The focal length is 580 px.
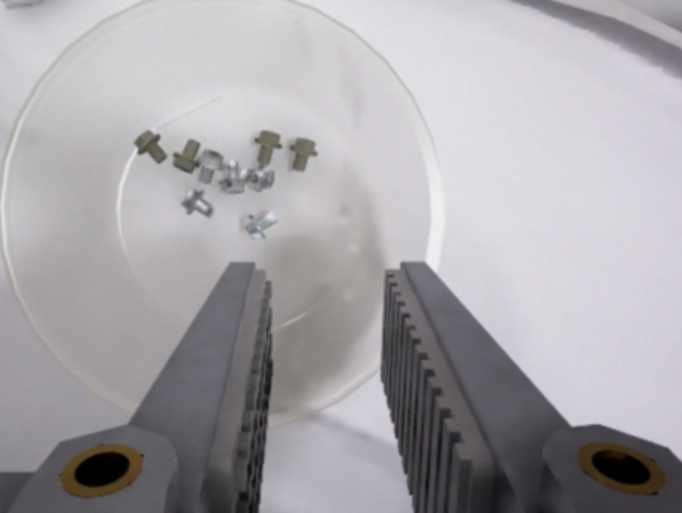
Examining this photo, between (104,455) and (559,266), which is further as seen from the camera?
(559,266)

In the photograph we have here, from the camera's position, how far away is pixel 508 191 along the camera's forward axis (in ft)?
0.543

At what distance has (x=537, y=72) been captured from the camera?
0.161 m

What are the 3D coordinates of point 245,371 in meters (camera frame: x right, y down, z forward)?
(-0.012, 0.014, 0.070)

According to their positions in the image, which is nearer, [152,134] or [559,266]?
[152,134]

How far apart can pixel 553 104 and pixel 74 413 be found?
0.512 feet

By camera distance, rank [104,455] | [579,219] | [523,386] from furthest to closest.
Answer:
1. [579,219]
2. [523,386]
3. [104,455]

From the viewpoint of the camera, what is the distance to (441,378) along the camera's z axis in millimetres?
70

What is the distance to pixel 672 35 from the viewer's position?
5.79 inches

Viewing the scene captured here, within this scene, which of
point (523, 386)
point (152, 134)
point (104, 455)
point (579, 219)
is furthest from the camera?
point (579, 219)

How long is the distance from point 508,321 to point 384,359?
73 mm

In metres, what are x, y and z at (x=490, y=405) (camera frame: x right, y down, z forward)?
(0.016, 0.016, 0.063)

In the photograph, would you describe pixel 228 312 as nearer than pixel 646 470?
No

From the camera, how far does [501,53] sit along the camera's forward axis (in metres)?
0.159

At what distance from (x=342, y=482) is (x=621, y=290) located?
3.76 inches

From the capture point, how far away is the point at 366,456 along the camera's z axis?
168mm

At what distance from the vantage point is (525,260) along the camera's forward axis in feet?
0.553

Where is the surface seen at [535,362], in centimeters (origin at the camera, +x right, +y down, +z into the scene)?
(5.5, 3.0, 17.2)

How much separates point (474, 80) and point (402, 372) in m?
0.101

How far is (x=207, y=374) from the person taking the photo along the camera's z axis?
67mm

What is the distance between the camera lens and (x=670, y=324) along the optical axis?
0.175 m

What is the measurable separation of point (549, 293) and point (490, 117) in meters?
0.052

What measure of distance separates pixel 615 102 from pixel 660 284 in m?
0.053
